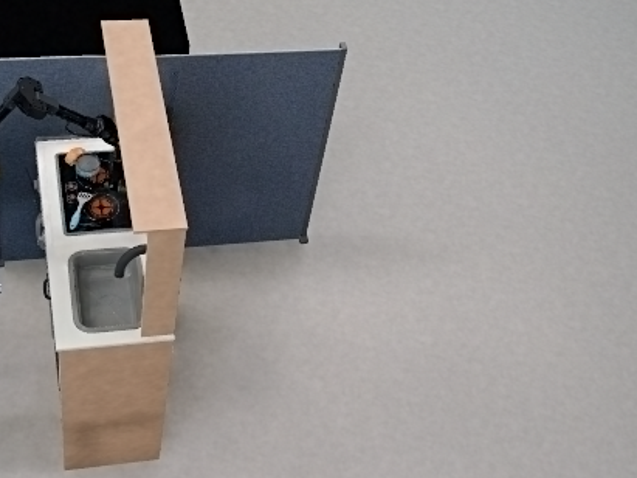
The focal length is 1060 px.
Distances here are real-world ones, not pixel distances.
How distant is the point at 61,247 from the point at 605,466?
1807 mm

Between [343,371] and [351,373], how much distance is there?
25 millimetres

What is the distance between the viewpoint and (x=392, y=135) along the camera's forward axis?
158.92 inches

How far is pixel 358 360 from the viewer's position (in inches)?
133.74

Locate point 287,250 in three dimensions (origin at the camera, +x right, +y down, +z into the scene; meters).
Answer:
(-0.106, 0.040, 3.618)

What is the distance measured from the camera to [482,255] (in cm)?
375.4

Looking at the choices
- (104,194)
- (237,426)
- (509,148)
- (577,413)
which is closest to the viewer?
(104,194)

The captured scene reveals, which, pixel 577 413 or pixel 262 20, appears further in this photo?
pixel 262 20

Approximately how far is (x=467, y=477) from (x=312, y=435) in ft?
1.579

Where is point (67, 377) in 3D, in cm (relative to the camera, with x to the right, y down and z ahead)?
(-62.0, 34.3, 259.1)

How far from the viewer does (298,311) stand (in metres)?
3.473

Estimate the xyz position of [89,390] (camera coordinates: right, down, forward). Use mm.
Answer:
(-582, 384, 2662)

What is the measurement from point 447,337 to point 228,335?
722mm

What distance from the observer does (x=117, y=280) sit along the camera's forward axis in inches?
105.78

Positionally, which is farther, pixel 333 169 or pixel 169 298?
pixel 333 169

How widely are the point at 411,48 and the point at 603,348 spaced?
148.1 centimetres

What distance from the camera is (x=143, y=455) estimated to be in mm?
3025

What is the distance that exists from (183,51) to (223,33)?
128.1 centimetres

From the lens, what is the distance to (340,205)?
378.1cm

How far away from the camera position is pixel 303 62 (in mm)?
3054

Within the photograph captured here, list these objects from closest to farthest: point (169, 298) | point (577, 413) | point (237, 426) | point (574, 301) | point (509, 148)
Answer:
point (169, 298) → point (237, 426) → point (577, 413) → point (574, 301) → point (509, 148)

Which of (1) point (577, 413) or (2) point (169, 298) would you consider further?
(1) point (577, 413)

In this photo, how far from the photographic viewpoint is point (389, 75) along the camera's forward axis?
423.8cm
